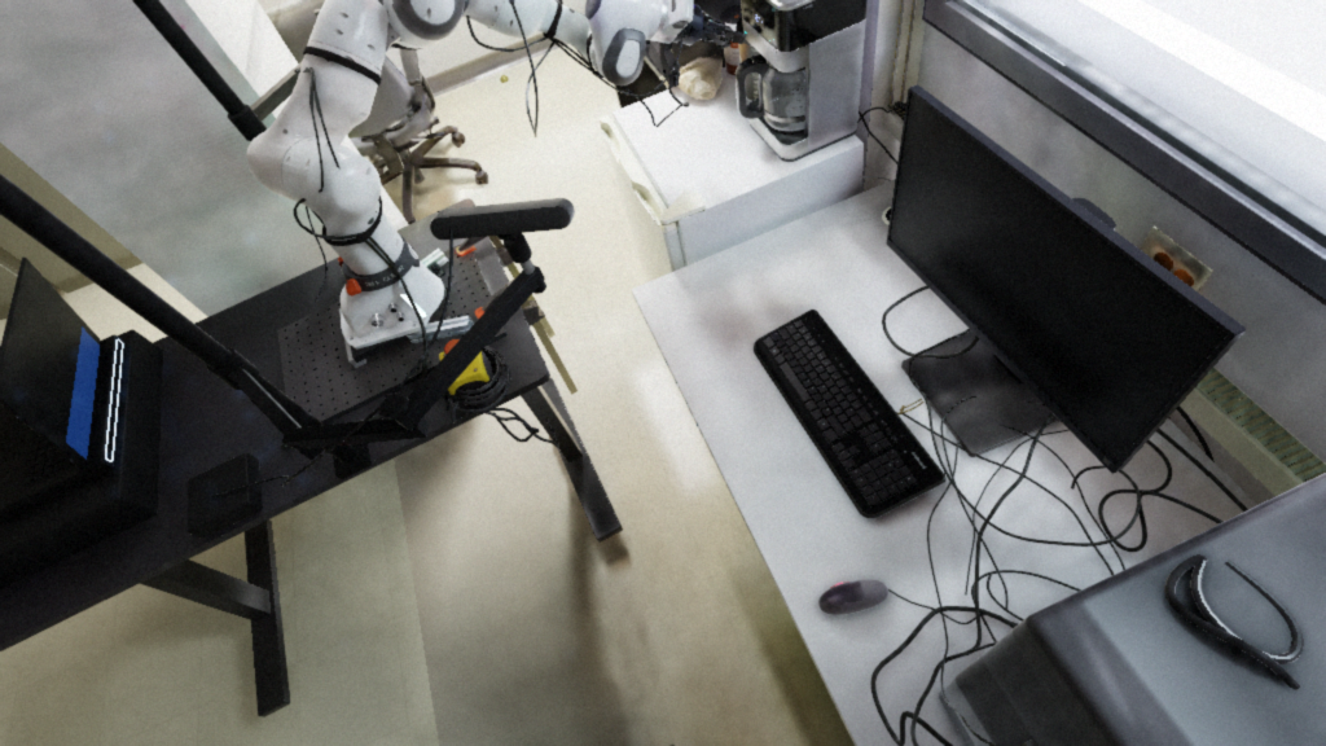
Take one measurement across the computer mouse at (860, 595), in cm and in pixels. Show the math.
Actual size ≈ 11.5 cm
Edge pixels: (818, 602), (888, 591)
Size in the image = √((888 - 818)² + (602 - 591)²) = 71 px
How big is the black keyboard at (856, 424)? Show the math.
Actual size ≈ 44.7 cm
Edge pixels: (788, 321), (907, 502)
Size in the image = √((907 - 788)² + (502 - 321)²) = 217 px
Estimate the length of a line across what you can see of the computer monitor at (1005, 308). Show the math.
Actual size ≈ 55.2 cm
Edge pixels: (890, 214), (1155, 431)
Size in the image = √((1155 - 890)² + (431 - 214)²) = 343 px
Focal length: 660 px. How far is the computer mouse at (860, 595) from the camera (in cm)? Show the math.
Depth = focal length · actual size / size in the image = 660 · 11.5 / 71 = 106.9 cm
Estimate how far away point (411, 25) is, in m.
1.044
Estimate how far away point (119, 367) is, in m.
1.353
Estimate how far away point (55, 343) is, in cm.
121.5
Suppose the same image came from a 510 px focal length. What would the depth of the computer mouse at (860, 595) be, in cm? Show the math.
Depth = focal length · actual size / size in the image = 510 · 11.5 / 71 = 82.6 cm
